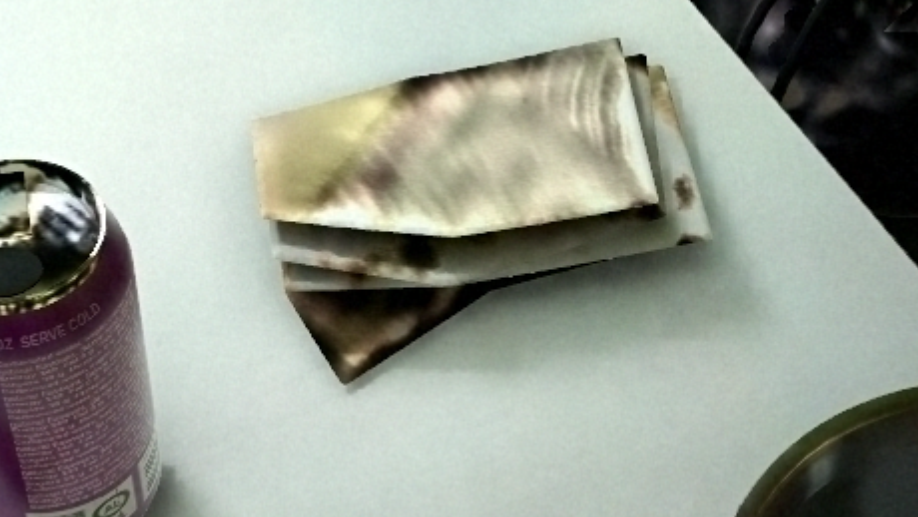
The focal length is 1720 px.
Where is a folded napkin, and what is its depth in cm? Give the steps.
Position in the image: (444, 140)
Opposite edges: (259, 194), (638, 119)
Apparent size = √((638 − 259)² + (194 − 119)²) = 386 px
Real size ≈ 14.7 cm
Depth = focal length × real size / apparent size = 1720 × 14.7 / 386 = 65.5 cm
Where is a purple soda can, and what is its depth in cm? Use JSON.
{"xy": [8, 274], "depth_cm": 46.5}
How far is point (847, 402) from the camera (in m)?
0.57
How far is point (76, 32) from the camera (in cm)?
71.9
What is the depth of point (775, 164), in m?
0.65
